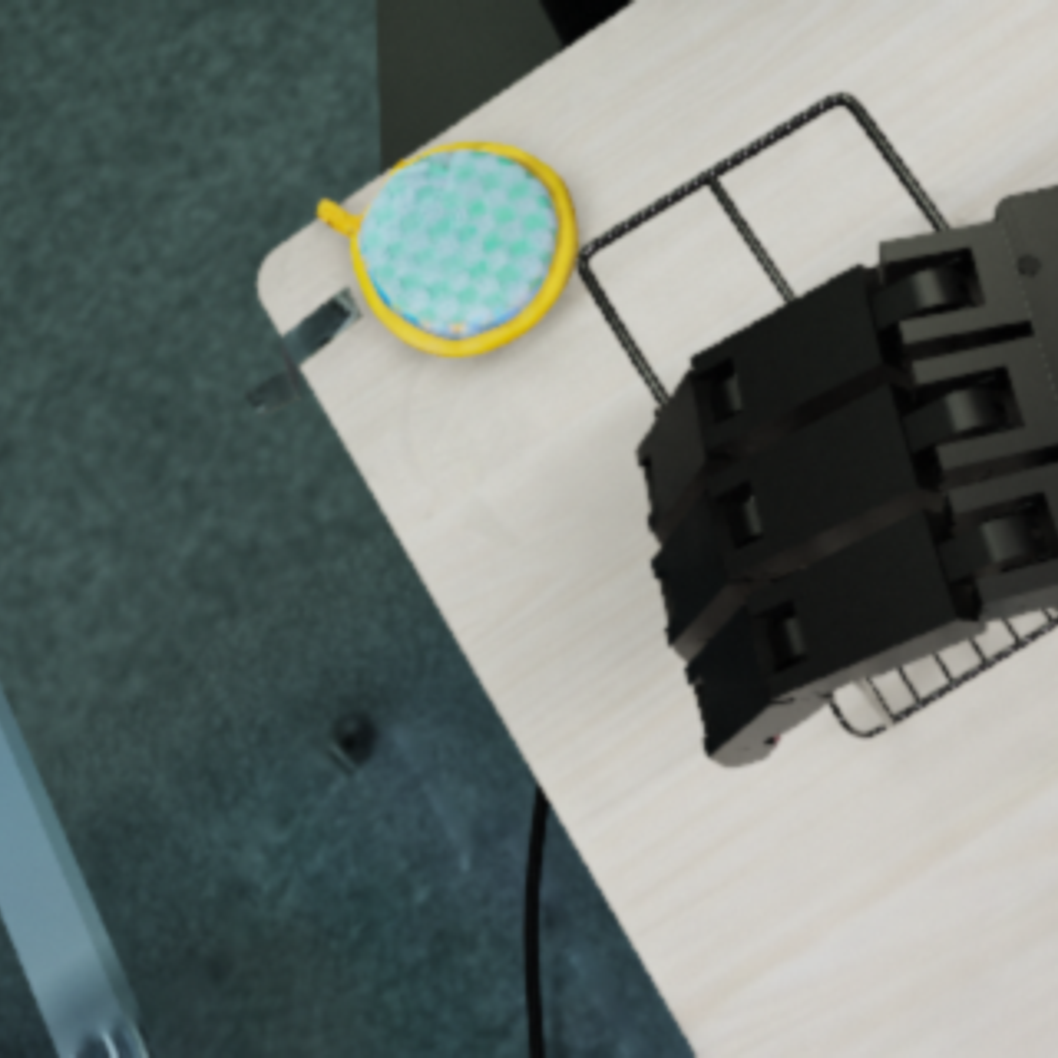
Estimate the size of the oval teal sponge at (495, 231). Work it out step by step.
Real size ~ 12.3 cm
Endpoints: (364, 297), (568, 195)
Size in pixels = sqrt((568 - 364)**2 + (297 - 195)**2) = 228 px
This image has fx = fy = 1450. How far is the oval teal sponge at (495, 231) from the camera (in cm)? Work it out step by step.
Depth = focal length * real size / size in pixels = 1450 * 12.3 / 228 = 78.2 cm
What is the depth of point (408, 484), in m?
0.771
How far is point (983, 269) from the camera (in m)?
0.351
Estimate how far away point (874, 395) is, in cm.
35.5
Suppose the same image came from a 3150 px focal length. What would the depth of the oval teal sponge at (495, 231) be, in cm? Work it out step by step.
Depth = focal length * real size / size in pixels = 3150 * 12.3 / 228 = 169.9 cm
